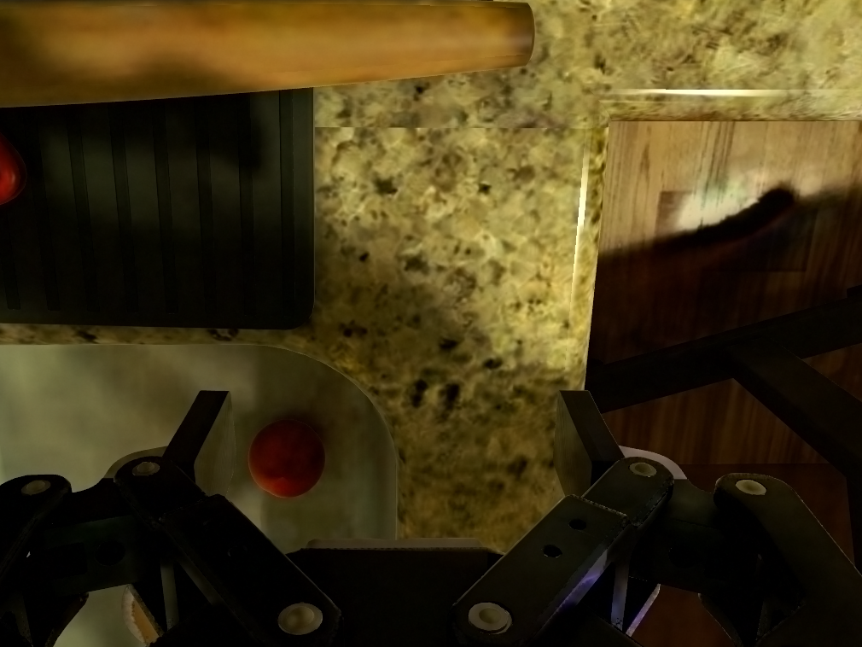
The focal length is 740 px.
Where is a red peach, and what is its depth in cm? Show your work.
Pixel: (273, 458)
Endpoints: (286, 419), (286, 497)
Size in pixels = 497 - 419 = 78 px
Real size ~ 6.5 cm
Depth = focal length * real size / size in pixels = 740 * 6.5 / 78 = 61.7 cm
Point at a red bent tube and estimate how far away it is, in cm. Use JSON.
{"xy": [2, 194], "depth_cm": 32.8}
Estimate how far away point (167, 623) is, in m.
0.130
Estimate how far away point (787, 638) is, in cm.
10.0
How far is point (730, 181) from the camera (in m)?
1.280
